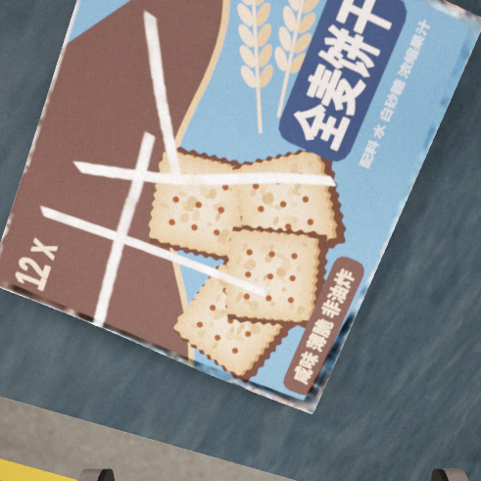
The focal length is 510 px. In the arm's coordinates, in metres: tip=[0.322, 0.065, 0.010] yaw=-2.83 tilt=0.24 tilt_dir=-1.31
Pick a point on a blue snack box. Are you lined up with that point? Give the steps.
Blue snack box: at (217, 190)
Going straight down, the gripper lands at: (270, 381)
Error right in the image ≈ -0.020 m
Error up in the image ≈ 0.078 m
Image right, in the arm's axes = (cos(yaw), sin(yaw)) = (cos(-2.83), sin(-2.83)) = (-0.952, -0.307)
Image up, in the arm's axes = (-sin(yaw), cos(yaw)) = (0.307, -0.952)
Move = error right × image right + error up × image up = -0.020 × (-0.952, -0.307) + 0.078 × (0.307, -0.952) = (0.043, -0.068) m
New position = tip + move = (0.322, 0.065) + (0.043, -0.068) = (0.365, -0.003) m
Length of the move = √(0.043² + (-0.068)²) = 0.080 m
Lined up (within 0.02 m)? 0.080 ≥ 0.02, so no
